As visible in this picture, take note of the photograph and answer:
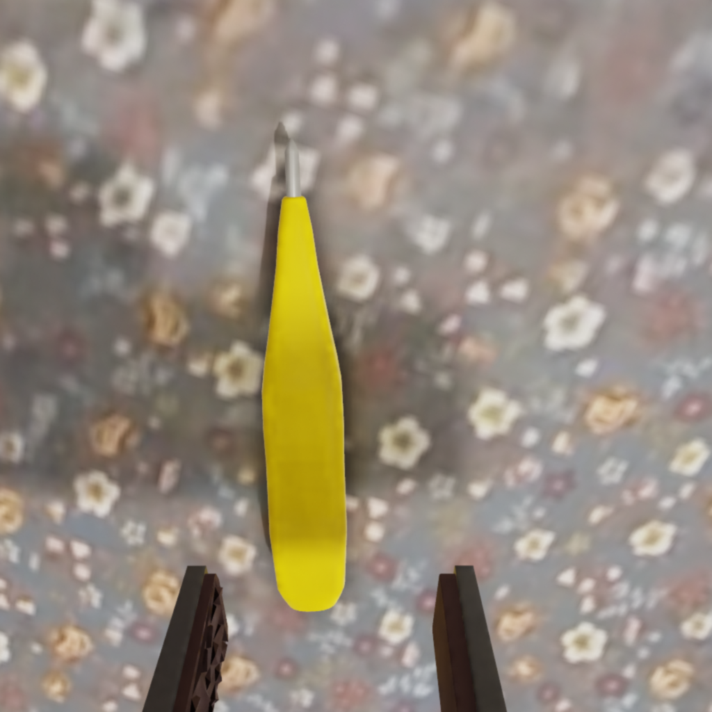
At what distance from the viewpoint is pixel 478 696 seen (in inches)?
3.73

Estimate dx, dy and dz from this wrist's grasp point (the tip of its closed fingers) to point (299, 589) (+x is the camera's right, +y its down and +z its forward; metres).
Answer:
(-0.009, 0.009, 0.028)

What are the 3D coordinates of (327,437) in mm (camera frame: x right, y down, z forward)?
(-6, 18, 133)

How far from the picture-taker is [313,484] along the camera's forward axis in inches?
5.39

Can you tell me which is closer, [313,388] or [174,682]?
[174,682]

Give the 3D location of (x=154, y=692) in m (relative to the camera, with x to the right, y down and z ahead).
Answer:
(-0.032, 0.053, 0.095)

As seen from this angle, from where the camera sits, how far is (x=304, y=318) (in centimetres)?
12.6

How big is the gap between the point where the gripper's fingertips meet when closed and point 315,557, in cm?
2.5

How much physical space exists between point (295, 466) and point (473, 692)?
58 mm

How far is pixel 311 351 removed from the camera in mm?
127

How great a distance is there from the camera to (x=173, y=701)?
94 mm

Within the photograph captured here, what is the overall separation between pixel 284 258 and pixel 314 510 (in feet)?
0.190

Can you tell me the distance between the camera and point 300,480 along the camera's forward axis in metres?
0.136

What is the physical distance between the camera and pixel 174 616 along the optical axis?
10.6cm

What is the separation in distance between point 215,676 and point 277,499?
38 millimetres

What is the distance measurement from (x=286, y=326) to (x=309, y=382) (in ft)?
0.042

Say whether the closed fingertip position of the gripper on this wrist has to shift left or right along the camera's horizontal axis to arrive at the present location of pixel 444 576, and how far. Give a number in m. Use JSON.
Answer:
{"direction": "right", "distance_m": 0.021}

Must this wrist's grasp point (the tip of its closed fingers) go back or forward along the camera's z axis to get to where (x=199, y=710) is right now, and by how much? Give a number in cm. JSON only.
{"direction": "back", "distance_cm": 1.8}

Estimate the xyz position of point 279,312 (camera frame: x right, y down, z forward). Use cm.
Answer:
(-1.6, -0.9, 12.5)

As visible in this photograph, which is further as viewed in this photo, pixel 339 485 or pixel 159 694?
pixel 339 485

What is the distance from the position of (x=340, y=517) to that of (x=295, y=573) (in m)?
0.019

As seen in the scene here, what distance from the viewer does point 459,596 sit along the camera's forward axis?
0.109 metres

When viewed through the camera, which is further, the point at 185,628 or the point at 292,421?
the point at 292,421

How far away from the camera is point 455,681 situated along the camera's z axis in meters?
0.097
